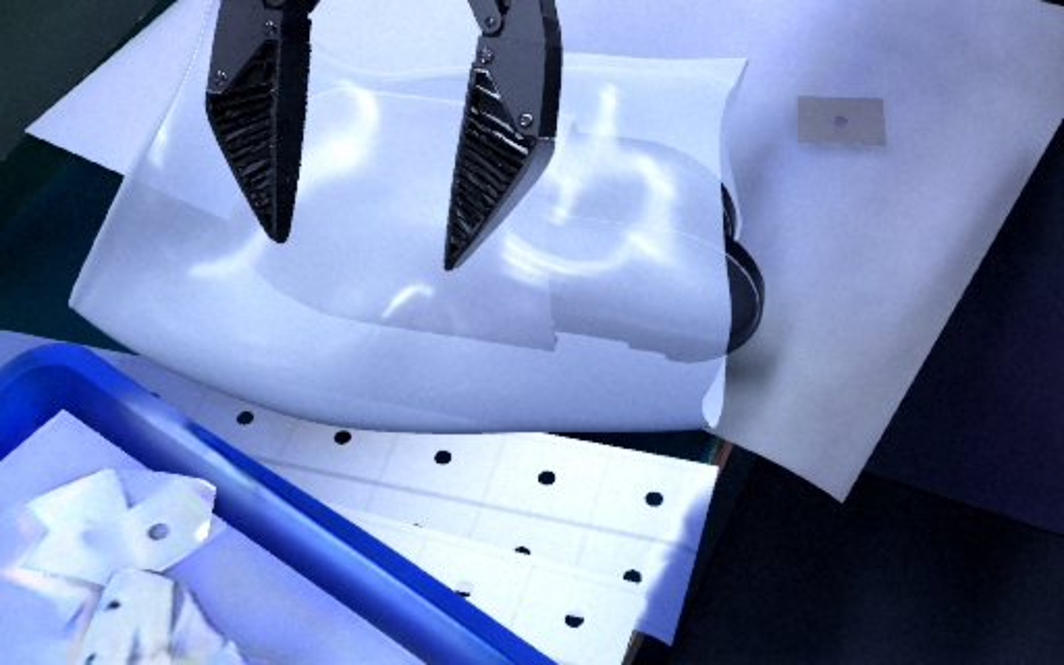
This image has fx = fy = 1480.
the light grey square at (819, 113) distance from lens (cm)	79.1
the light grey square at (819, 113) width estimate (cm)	4.5
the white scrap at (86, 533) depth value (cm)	62.9
